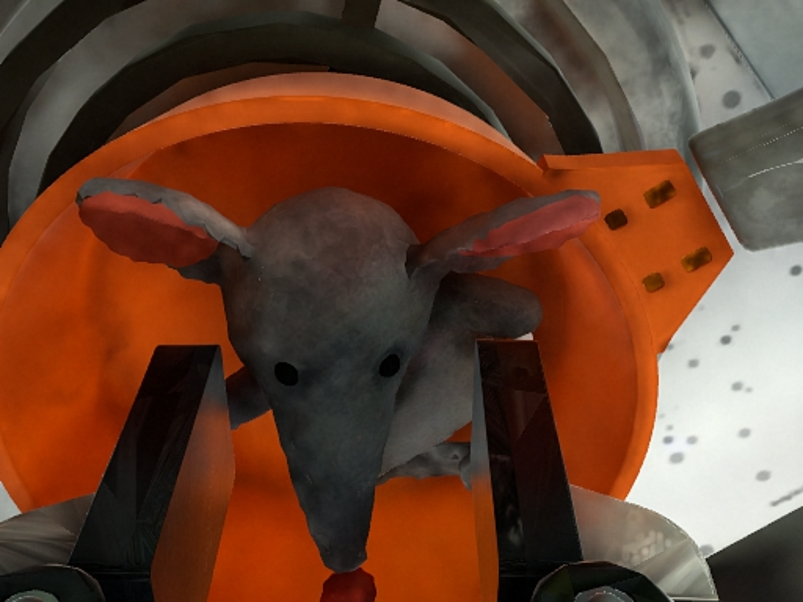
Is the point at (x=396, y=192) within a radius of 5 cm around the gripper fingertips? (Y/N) Y
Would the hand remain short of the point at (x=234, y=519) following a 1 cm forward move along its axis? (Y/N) Y
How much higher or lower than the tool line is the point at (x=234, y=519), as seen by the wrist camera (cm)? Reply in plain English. The up/down offset of the point at (x=234, y=519) from the tool axis, in the tool frame, is 4.0 cm down.
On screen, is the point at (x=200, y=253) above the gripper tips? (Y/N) Y.
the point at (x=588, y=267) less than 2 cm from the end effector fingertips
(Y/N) N
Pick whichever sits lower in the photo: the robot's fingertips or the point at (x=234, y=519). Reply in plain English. In the photo, the point at (x=234, y=519) appears lower than the robot's fingertips.
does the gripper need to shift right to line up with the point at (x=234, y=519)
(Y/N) N
